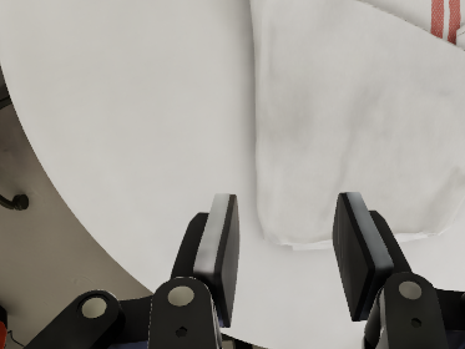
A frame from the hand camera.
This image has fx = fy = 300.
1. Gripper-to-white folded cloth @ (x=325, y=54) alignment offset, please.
Just 21 millimetres right and 47 millimetres up.
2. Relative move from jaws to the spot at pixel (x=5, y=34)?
The spot at pixel (x=5, y=34) is 138 millimetres left, 74 millimetres up and 37 millimetres forward.
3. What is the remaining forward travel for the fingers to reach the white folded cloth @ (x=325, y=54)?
Close to 60 millimetres.
